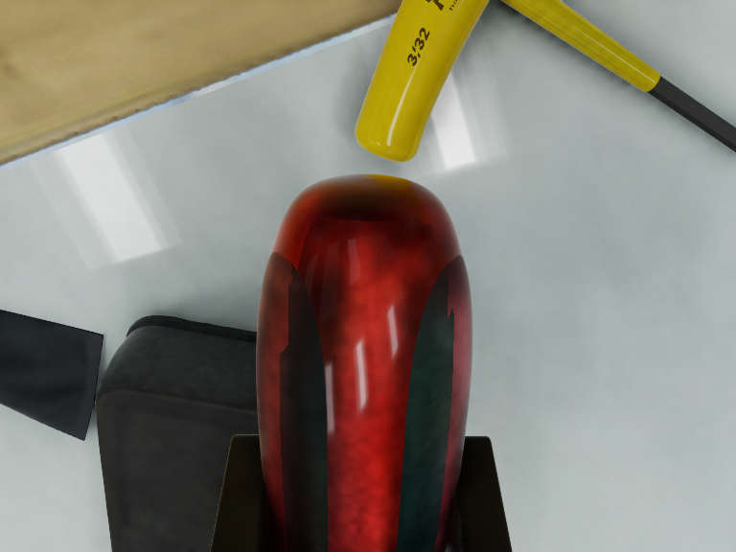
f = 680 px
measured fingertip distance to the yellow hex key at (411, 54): 3.0 in
